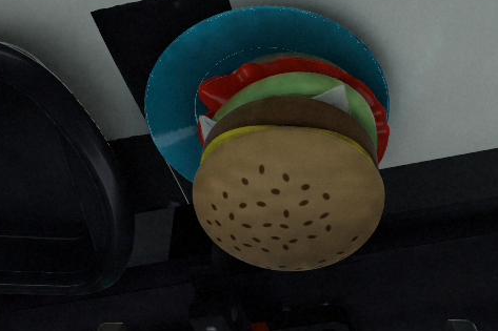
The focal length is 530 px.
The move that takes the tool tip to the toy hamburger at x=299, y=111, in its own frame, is 0.5 cm right, 4.7 cm up and 4.7 cm forward.
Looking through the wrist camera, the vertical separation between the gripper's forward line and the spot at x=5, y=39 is 6.2 cm up.
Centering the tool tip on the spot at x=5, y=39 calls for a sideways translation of 10.3 cm left.
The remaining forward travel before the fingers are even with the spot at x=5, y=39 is 8.5 cm.
